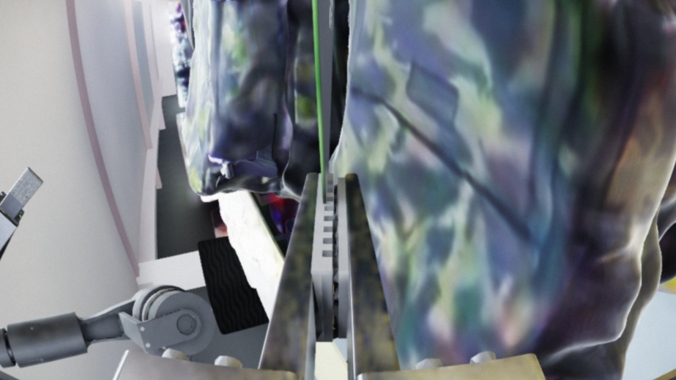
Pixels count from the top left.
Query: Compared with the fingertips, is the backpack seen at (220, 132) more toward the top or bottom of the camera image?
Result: Top
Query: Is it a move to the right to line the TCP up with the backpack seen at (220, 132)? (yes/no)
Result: No
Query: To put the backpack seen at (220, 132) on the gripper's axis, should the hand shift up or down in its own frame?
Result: down
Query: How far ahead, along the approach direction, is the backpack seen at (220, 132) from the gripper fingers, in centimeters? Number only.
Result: 34.9
